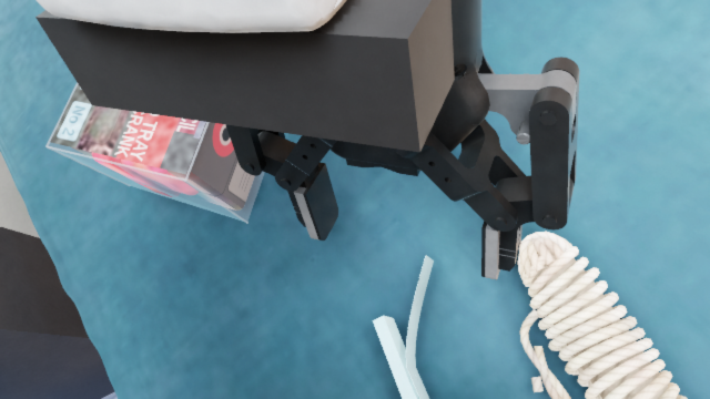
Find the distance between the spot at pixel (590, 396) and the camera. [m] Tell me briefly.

Around 0.250 m.

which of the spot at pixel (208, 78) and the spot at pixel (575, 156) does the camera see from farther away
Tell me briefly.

The farther one is the spot at pixel (575, 156).

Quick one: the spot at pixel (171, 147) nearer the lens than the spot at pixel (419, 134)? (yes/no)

No

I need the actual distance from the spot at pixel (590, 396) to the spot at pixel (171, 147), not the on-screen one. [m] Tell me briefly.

Roughly 0.256 m.

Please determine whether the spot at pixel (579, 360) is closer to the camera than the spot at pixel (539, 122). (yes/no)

No

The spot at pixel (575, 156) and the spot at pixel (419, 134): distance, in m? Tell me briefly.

Estimated: 0.116 m.

